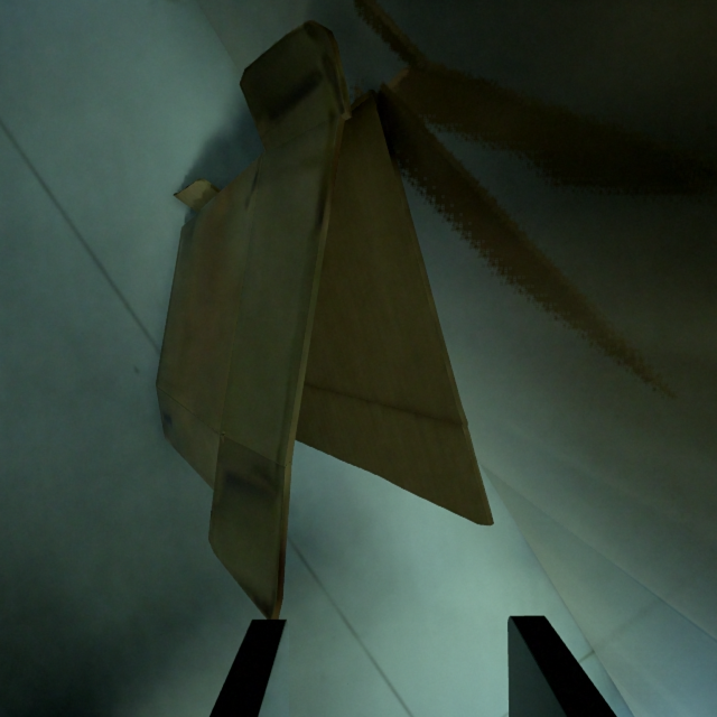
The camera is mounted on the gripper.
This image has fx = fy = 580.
please estimate depth for the brown cardboard box seen at 309,281
(1) 0.204 metres
(2) 0.397 metres
Answer: (1) 0.204 metres
Looking at this photo, what's the depth of the spot at pixel 64,260?
(1) 0.453 metres
(2) 0.213 metres
Answer: (1) 0.453 metres
I'd like the distance from the camera to the spot at pixel 22,102.
(1) 0.435 metres
(2) 0.690 metres
(3) 1.095 metres
Answer: (1) 0.435 metres
For this image, determine the depth of the spot at pixel 440,118.
(1) 0.180 metres
(2) 0.102 metres
(3) 0.057 metres
(4) 0.032 metres
Answer: (1) 0.180 metres
The spot at pixel 271,555 is it farther from camera than the spot at pixel 494,425?
(1) No
(2) Yes
Answer: (1) No
